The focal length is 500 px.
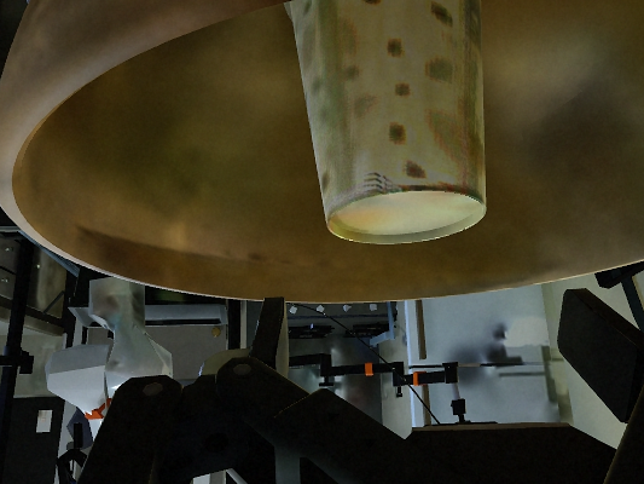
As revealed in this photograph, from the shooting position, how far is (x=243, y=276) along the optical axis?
29.7 centimetres

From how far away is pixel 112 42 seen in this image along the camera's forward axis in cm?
8.4

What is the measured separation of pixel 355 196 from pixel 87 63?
0.099 m

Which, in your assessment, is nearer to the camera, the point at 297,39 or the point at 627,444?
the point at 627,444

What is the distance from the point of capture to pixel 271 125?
0.952 feet

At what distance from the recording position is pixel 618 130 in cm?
24.5

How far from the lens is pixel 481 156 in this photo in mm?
181

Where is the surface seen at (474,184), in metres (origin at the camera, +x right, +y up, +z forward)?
(0.052, 0.020, 0.172)

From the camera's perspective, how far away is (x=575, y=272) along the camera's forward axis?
0.272 metres

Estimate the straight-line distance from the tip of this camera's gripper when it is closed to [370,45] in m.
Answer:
0.091

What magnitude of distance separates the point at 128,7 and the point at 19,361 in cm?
133.7

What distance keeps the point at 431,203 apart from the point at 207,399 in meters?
0.113

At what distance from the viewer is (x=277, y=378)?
0.107m

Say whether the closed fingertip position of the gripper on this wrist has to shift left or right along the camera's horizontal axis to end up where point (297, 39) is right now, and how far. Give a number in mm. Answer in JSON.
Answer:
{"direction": "left", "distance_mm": 42}

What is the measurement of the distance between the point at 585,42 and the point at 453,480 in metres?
0.225

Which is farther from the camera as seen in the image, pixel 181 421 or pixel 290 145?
pixel 290 145

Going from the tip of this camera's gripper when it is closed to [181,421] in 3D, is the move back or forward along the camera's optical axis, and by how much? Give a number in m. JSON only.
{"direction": "back", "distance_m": 0.066}

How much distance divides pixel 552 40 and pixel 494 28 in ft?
0.091

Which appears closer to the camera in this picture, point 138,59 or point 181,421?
point 181,421

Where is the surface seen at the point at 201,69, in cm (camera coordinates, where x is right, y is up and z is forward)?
(-5.8, 8.3, 24.2)

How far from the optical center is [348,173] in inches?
6.84

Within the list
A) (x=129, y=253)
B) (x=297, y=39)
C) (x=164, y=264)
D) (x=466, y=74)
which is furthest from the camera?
(x=164, y=264)

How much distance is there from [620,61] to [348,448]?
8.87 inches

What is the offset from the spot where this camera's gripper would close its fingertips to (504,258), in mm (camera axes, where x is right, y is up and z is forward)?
(78, 11, 131)

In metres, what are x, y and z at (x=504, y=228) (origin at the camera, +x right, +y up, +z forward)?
(0.110, 0.008, 0.303)

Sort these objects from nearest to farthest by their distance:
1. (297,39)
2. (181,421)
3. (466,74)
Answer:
(181,421), (466,74), (297,39)

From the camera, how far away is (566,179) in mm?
276
